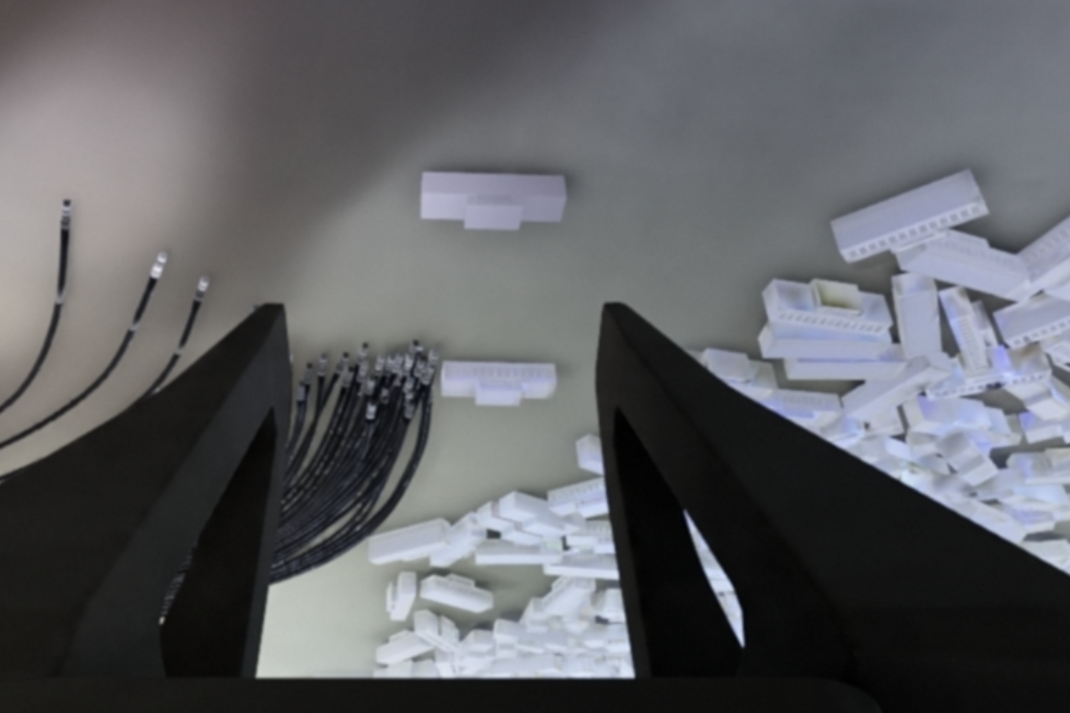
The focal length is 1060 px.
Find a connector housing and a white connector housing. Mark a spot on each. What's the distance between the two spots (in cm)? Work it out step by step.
Connector housing: pixel (961, 250), depth ~ 22.2 cm
White connector housing: pixel (460, 197), depth ~ 20.5 cm
Offset across the image ~ 10.6 cm
Depth offset = 22.2 - 20.5 = 1.7 cm
Straight-line distance = sqrt(offset across the image**2 + depth offset**2) = sqrt(10.6**2 + 1.7**2) = 10.7 cm
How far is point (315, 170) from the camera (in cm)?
20.7
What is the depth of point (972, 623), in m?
0.068
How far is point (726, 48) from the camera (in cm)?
18.4
